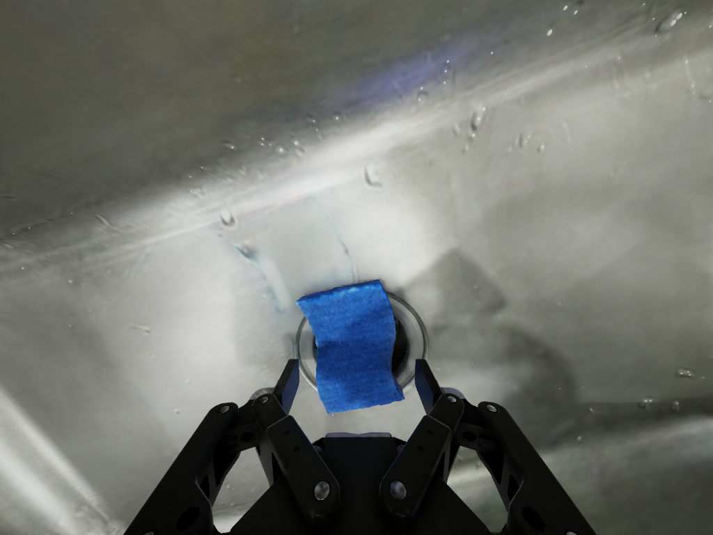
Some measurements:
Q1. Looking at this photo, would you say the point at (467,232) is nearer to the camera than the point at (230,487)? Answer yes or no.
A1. Yes.

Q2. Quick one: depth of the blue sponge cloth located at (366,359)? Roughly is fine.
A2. 17 cm.

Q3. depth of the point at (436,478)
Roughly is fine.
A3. 8 cm.

